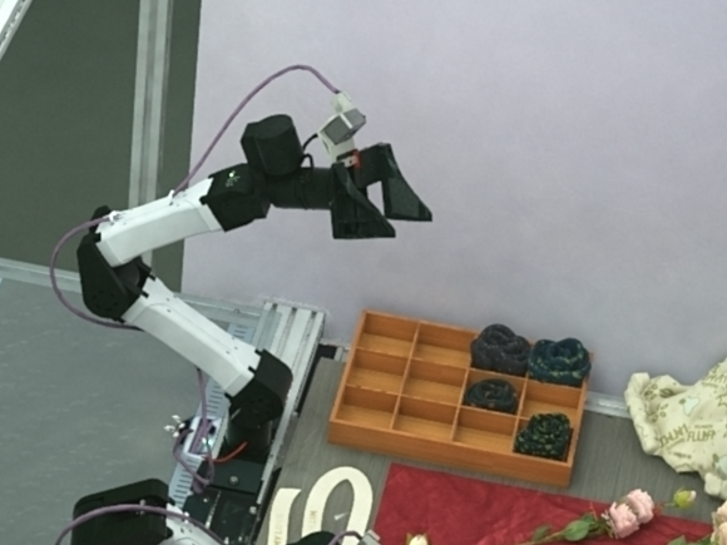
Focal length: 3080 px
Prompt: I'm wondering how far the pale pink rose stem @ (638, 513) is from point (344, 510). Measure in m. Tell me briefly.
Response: Somewhere around 0.41m.

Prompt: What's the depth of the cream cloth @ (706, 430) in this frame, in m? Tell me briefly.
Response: Roughly 4.37m from the viewpoint.

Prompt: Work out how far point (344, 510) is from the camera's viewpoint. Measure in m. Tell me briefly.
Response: Roughly 4.26m from the viewpoint.

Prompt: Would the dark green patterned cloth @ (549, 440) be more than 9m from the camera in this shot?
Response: no

